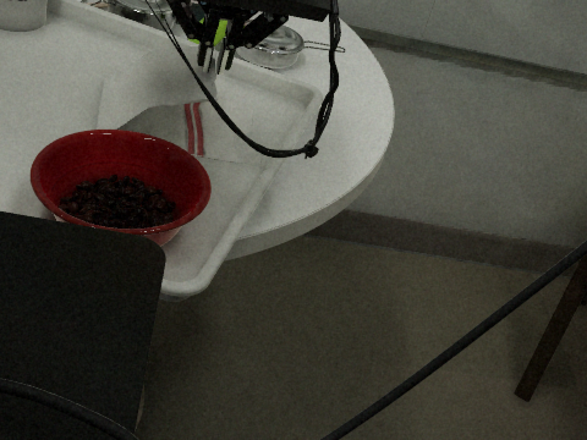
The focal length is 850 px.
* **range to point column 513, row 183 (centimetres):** 202.8
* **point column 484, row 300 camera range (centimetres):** 206.6
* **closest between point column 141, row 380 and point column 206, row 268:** point column 141, row 380
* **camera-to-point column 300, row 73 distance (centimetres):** 117.2
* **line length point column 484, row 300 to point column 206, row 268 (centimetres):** 142.6
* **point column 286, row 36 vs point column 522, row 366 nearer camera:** point column 286, row 36
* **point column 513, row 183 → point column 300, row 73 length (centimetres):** 100.6
